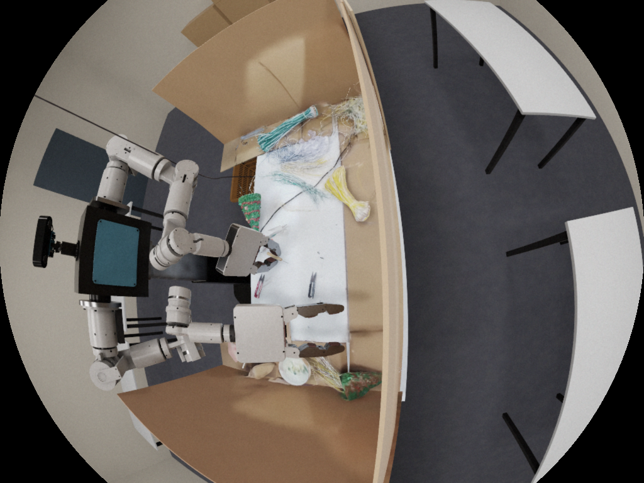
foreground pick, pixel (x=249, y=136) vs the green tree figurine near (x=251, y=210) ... green tree figurine near (x=251, y=210)
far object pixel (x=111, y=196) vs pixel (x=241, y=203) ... pixel (x=241, y=203)
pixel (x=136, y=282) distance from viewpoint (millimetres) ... 580
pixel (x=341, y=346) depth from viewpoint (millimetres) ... 567
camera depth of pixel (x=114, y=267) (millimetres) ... 505
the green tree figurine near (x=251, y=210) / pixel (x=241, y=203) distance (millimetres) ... 59
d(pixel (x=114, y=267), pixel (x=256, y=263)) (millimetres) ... 528
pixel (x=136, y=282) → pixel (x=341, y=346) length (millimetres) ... 722
